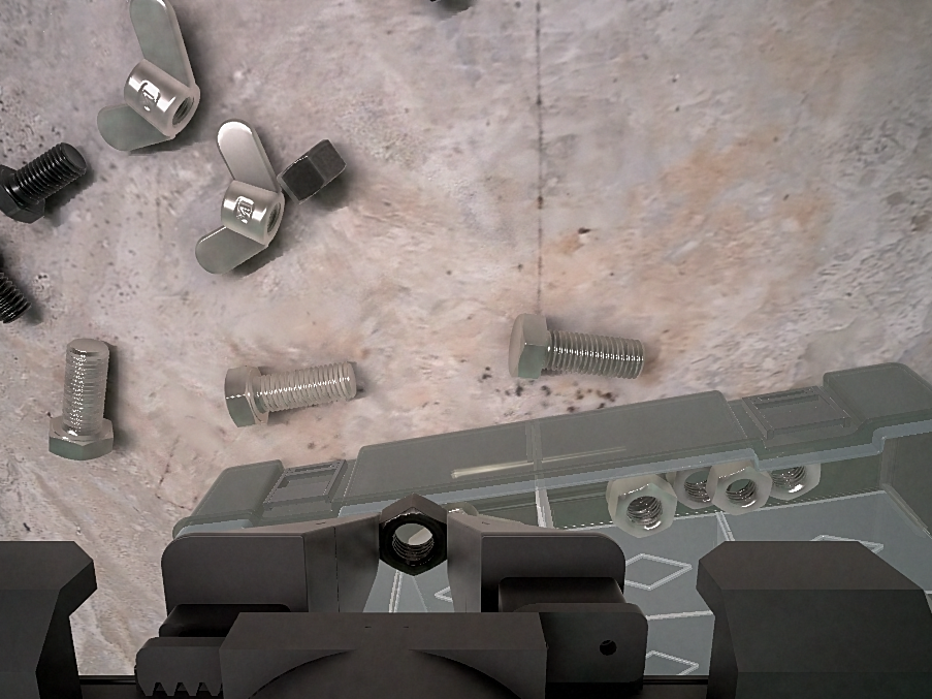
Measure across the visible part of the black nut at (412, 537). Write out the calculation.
Physical size ≈ 2.5 cm
Edges: (412, 575), (413, 493)
Size in pixels = √((413 − 412)² + (575 − 493)²) = 82 px
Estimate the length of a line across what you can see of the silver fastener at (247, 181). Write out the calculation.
Physical size ≈ 4.8 cm
Edges: (231, 269), (256, 134)
Size in pixels = √((256 − 231)² + (269 − 134)²) = 137 px
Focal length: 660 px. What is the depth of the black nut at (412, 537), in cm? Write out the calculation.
Depth = focal length × physical size / size in pixels = 660 × 2.5 / 82 = 20.1 cm
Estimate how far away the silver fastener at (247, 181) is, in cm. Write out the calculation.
Depth = focal length × physical size / size in pixels = 660 × 4.8 / 137 = 23.1 cm
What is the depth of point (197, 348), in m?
0.277
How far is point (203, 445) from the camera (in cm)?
30.3
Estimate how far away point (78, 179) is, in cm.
24.4
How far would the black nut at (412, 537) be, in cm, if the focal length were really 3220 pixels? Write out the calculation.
Depth = focal length × physical size / size in pixels = 3220 × 2.5 / 82 = 98.2 cm
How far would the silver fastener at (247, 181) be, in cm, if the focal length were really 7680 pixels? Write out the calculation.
Depth = focal length × physical size / size in pixels = 7680 × 4.8 / 137 = 269.1 cm
